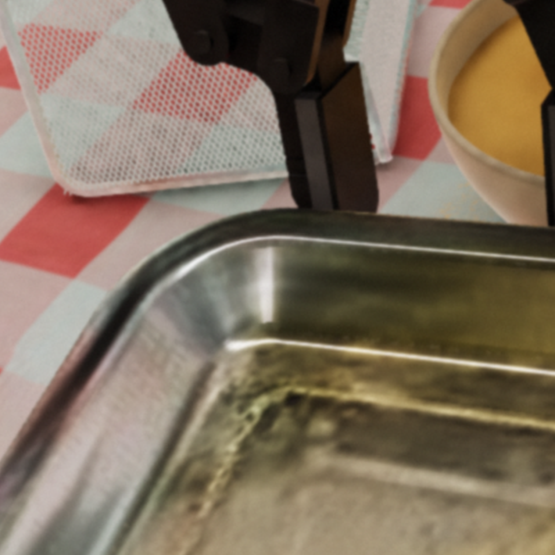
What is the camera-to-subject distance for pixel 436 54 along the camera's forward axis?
39.1 centimetres

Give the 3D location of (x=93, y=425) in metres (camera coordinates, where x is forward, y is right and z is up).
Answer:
(0.290, -0.037, -0.030)

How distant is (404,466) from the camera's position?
28.0 cm

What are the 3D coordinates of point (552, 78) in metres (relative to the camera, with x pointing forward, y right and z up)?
(0.280, 0.054, 0.039)

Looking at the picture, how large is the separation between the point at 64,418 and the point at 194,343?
0.04m

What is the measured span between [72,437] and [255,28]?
96 millimetres

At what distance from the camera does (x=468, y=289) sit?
297 millimetres

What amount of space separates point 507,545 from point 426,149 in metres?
0.21

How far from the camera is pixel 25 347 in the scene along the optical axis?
0.43m

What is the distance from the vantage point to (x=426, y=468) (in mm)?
278

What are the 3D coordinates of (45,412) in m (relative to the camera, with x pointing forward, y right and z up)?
(0.291, -0.047, -0.027)

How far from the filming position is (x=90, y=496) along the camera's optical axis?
0.930ft

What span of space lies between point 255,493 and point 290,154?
0.263ft

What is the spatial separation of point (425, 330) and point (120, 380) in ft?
0.21

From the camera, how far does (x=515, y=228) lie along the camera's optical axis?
0.30m

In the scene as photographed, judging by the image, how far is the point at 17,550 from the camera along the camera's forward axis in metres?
0.27

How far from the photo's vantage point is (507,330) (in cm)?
29.4
